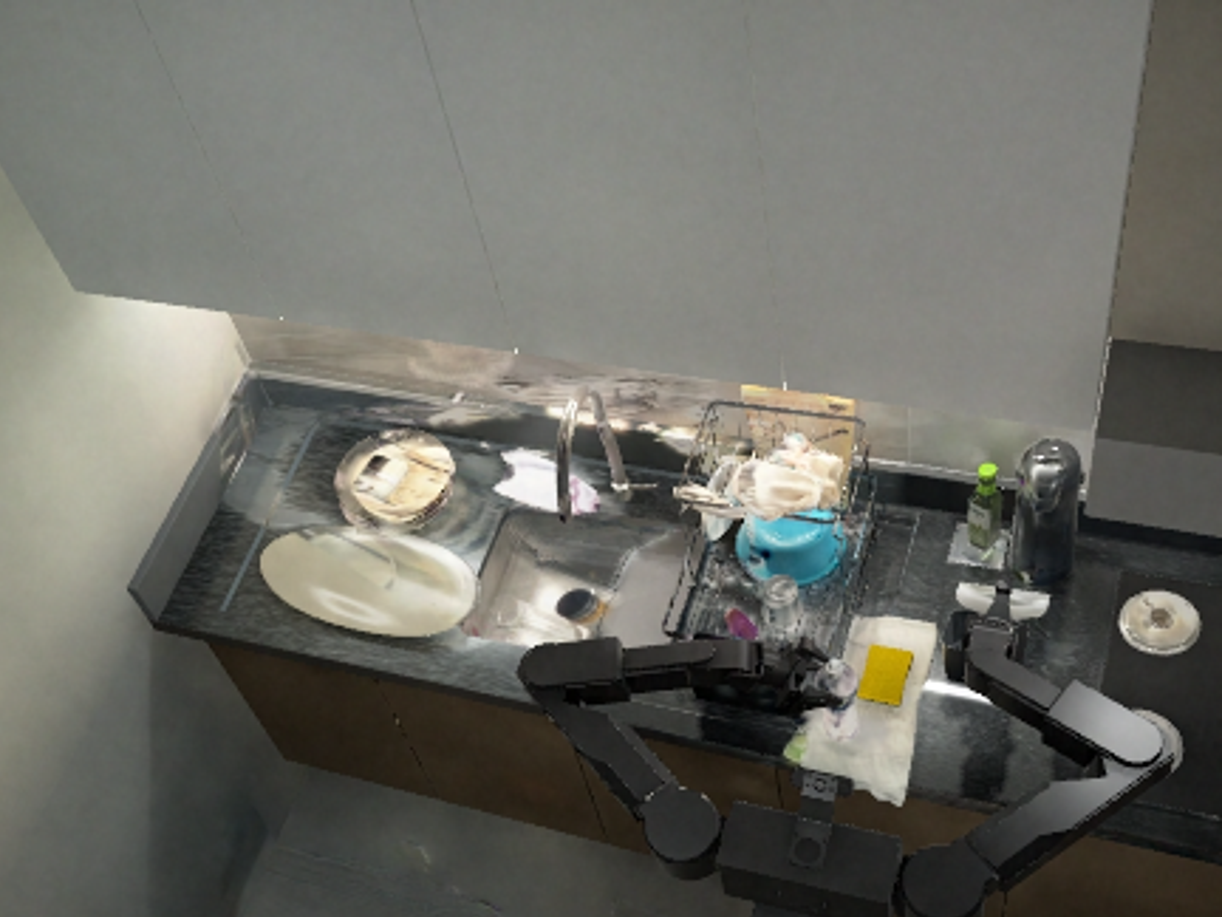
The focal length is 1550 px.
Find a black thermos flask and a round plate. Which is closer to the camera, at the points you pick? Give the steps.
Black thermos flask: at (1039, 525), depth ≈ 272.1 cm
Round plate: at (400, 505), depth ≈ 322.7 cm
Depths: 272.1 < 322.7
Answer: black thermos flask
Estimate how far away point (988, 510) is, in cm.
280.8
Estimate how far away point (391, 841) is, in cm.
386.9
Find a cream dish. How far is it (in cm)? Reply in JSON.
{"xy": [422, 581], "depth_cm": 313.9}
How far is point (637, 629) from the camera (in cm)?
313.2
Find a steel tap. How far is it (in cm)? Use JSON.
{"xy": [589, 391], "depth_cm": 287.3}
